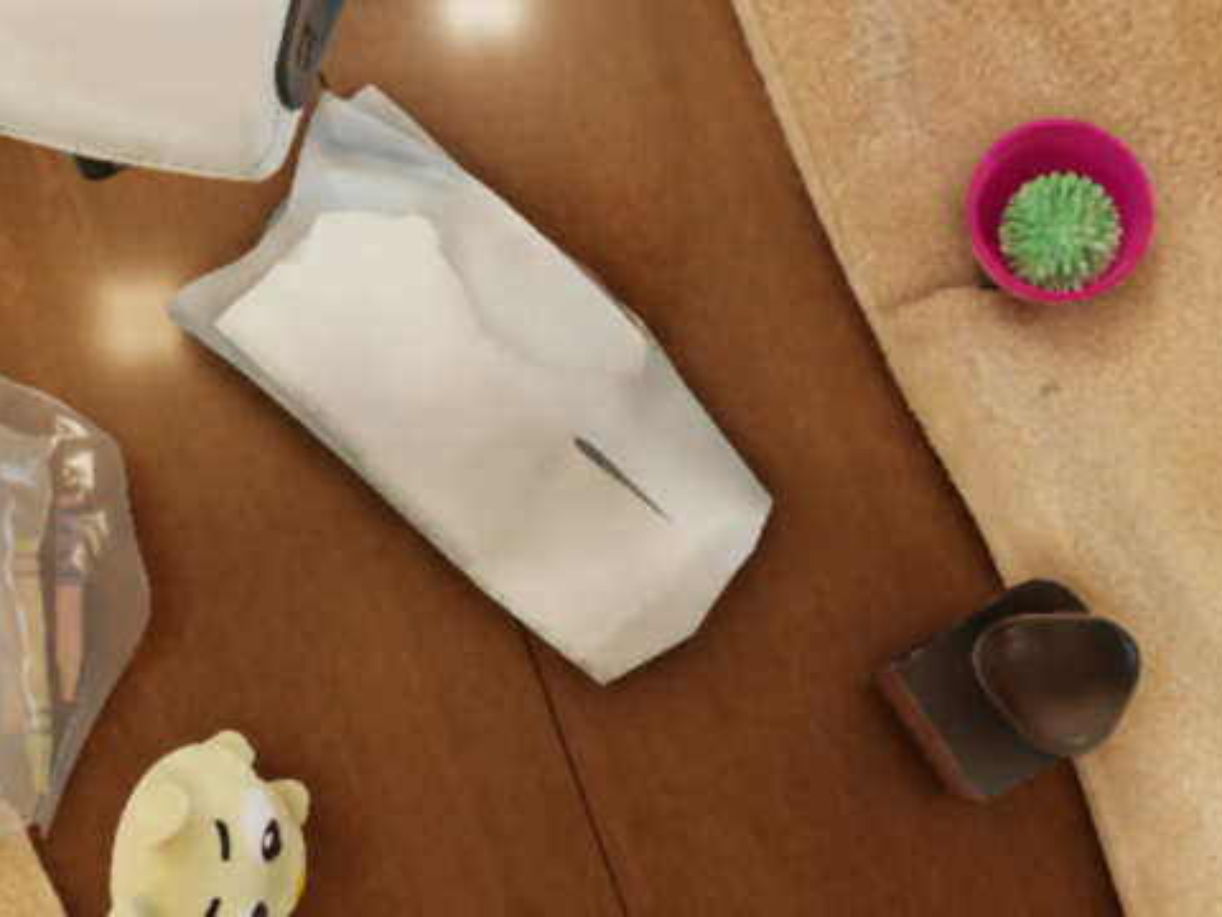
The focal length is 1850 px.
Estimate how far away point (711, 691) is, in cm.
59.8
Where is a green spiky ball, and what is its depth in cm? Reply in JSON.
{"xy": [1045, 217], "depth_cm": 58.1}
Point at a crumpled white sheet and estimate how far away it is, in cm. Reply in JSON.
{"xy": [431, 268], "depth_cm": 60.0}
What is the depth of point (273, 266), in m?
0.593
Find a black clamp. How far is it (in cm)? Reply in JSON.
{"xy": [1060, 676], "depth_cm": 47.8}
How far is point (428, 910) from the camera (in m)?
0.584
